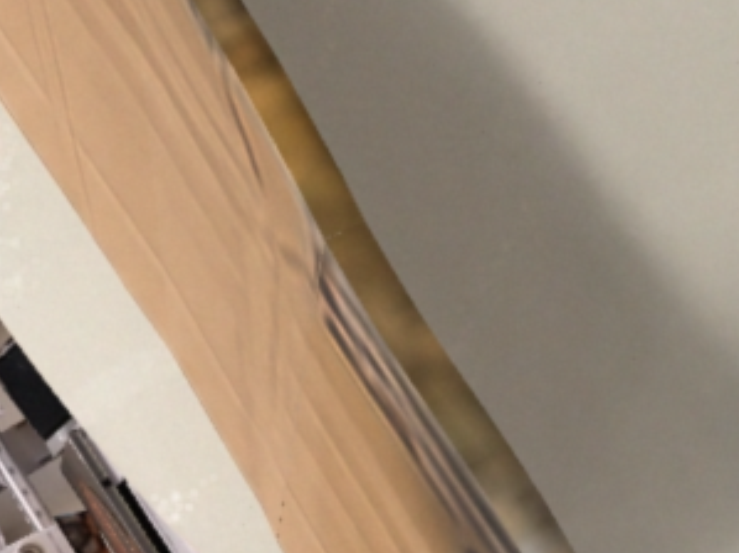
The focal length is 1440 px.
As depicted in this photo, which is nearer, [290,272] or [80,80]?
[290,272]

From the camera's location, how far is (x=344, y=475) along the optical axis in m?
0.14

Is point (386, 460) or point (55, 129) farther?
point (55, 129)

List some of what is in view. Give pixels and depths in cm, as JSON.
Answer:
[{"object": "brown cardboard", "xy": [297, 272], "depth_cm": 12.4}]

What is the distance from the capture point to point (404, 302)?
4.38 inches

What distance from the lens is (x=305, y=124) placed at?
0.11 meters

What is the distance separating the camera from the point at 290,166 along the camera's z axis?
0.11m

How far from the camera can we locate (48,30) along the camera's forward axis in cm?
18.5

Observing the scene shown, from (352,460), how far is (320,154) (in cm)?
3.8

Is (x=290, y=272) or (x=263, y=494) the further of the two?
(x=263, y=494)

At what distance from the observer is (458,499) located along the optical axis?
0.372 feet

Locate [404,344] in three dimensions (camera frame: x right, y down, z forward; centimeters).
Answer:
(0.3, 0.5, 11.0)

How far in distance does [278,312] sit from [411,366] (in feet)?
0.10

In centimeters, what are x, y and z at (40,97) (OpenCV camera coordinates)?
(-4.8, -2.6, 21.1)

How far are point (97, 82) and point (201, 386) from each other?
0.05 metres

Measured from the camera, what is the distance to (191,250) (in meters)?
0.17

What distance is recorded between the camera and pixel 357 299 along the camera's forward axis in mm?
111
